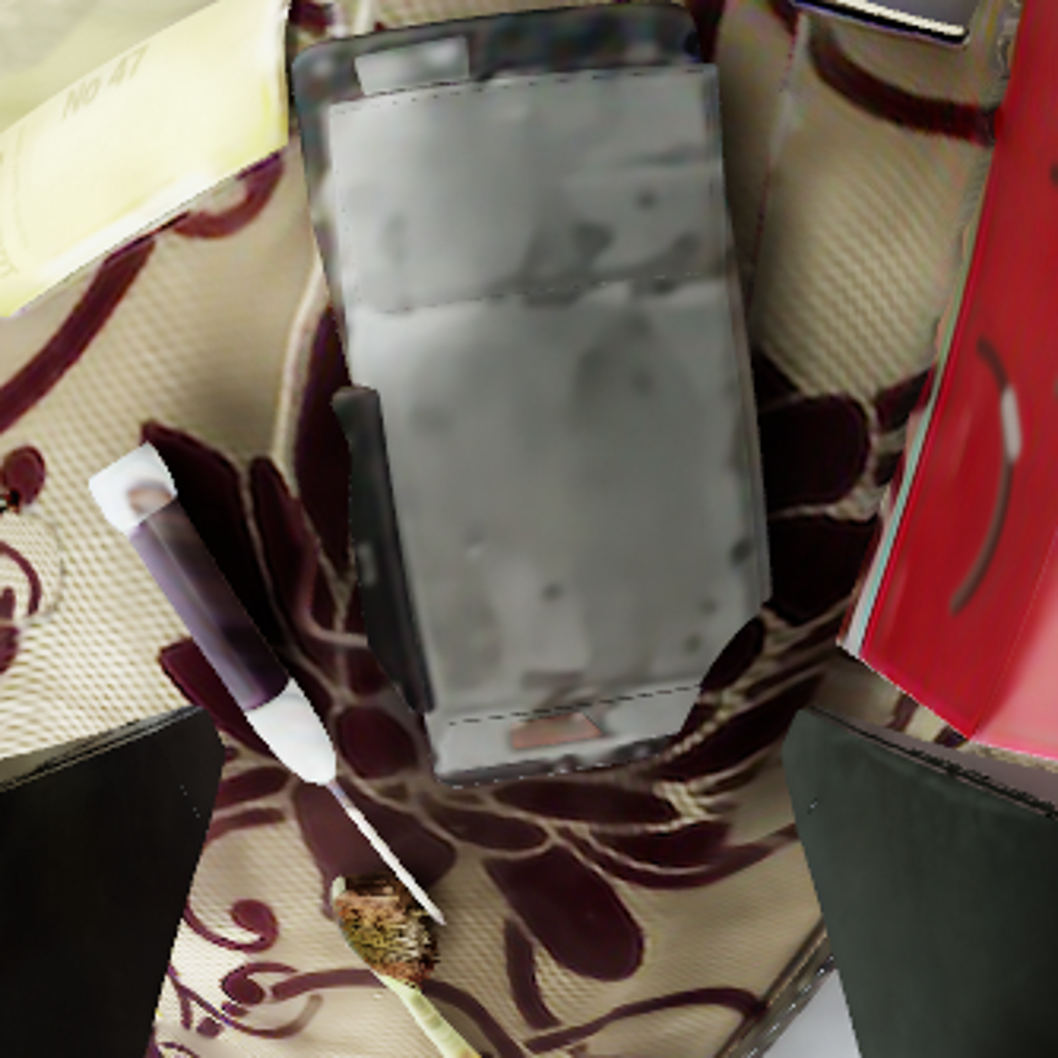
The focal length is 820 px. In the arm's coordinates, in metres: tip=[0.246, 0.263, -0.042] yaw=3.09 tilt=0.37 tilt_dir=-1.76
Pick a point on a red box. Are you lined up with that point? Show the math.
Red box: at (980, 644)
Going straight down, the gripper lands at: (492, 595)
Offset right in the image ≈ 0.077 m
Offset up in the image ≈ 0.004 m
Image right, in the arm's axes = (cos(yaw), sin(yaw)) = (cos(3.09), sin(3.09)) = (-0.999, 0.052)
Image up, in the arm's axes = (-sin(yaw), cos(yaw)) = (-0.052, -0.999)
Move = offset right × image right + offset up × image up = 0.077 × (-0.999, 0.052) + 0.004 × (-0.052, -0.999) = (-0.077, 0.000) m
New position = tip + move = (0.246, 0.263) + (-0.077, 0.000) = (0.169, 0.263) m
Distance to move = √((-0.077)² + 0.000²) = 0.077 m
Lined up (within 0.02 m)? 0.077 ≥ 0.02, so no
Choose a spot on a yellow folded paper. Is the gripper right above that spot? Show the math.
Yellow folded paper: at (93, 121)
Going straight down, the gripper lands at: (492, 595)
Offset right in the image ≈ -0.070 m
Offset up in the image ≈ 0.090 m
Image right, in the arm's axes = (cos(yaw), sin(yaw)) = (cos(3.09), sin(3.09)) = (-0.999, 0.052)
Image up, in the arm's axes = (-sin(yaw), cos(yaw)) = (-0.052, -0.999)
Move = offset right × image right + offset up × image up = -0.070 × (-0.999, 0.052) + 0.090 × (-0.052, -0.999) = (0.065, -0.094) m
New position = tip + move = (0.246, 0.263) + (0.065, -0.094) = (0.311, 0.169) m
Distance to move = √(0.065² + (-0.094)²) = 0.114 m
Lined up (within 0.02 m)? 0.114 ≥ 0.02, so no
